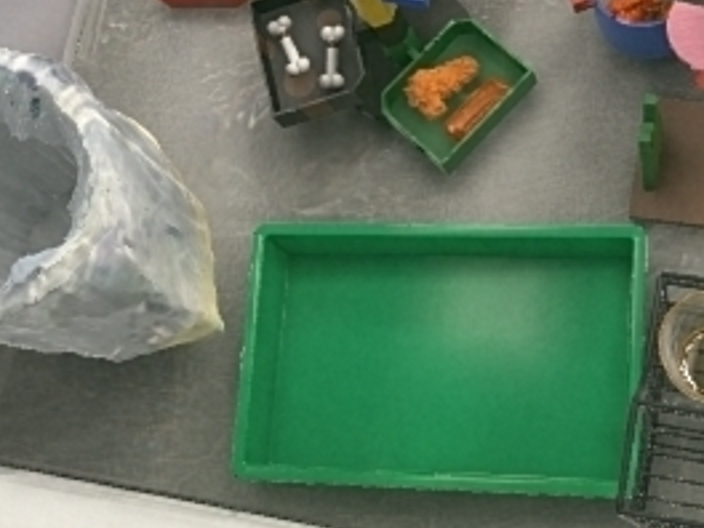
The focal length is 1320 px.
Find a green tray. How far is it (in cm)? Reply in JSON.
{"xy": [374, 326], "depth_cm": 127.9}
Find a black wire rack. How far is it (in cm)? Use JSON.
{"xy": [649, 366], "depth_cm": 102.9}
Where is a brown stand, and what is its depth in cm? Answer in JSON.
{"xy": [681, 177], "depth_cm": 124.5}
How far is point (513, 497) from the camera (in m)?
1.209
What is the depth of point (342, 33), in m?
1.290
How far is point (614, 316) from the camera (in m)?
1.233
